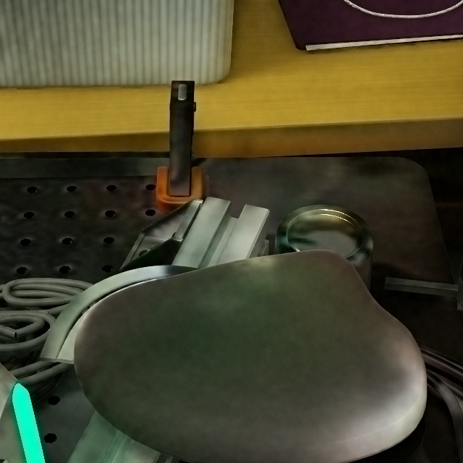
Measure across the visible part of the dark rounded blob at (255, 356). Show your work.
Actual span ≈ 18.3 cm
Opposite edges: (39, 356), (422, 356)
Span in pixels = 422 - 39 = 383 px
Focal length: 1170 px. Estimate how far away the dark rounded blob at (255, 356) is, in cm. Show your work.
Depth = focal length × actual span / span in pixels = 1170 × 18.3 / 383 = 55.9 cm
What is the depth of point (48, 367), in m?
0.62
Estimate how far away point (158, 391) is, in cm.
51.6
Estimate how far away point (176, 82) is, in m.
0.79
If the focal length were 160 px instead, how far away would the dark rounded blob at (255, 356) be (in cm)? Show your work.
Depth = focal length × actual span / span in pixels = 160 × 18.3 / 383 = 7.6 cm
